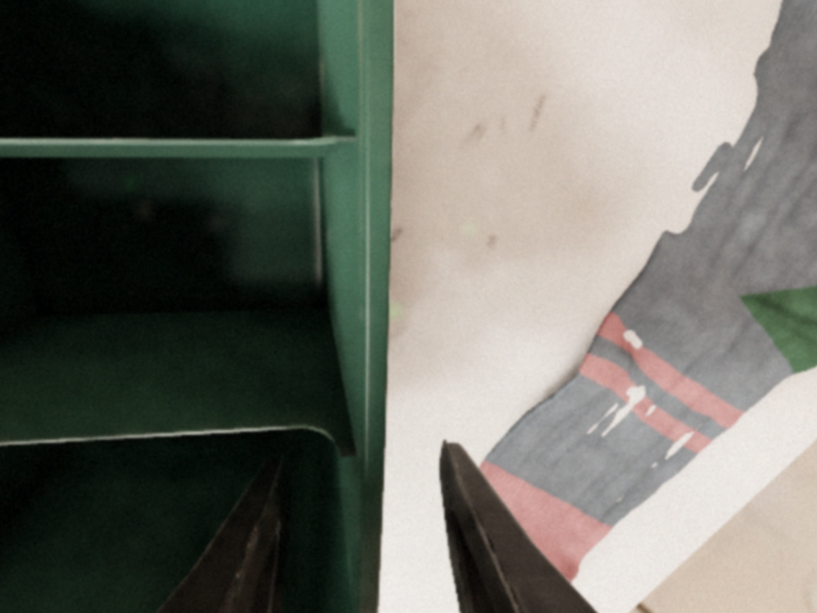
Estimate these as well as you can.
| TCP to the blue sock at (x=808, y=178) along tool axis | 0.074 meters |
| delta to pixel (x=136, y=35) (gripper frame) | left 0.068 meters, up 0.100 meters, forward 0.077 meters |
| the blue sock at (x=808, y=178) left/right of gripper | right |
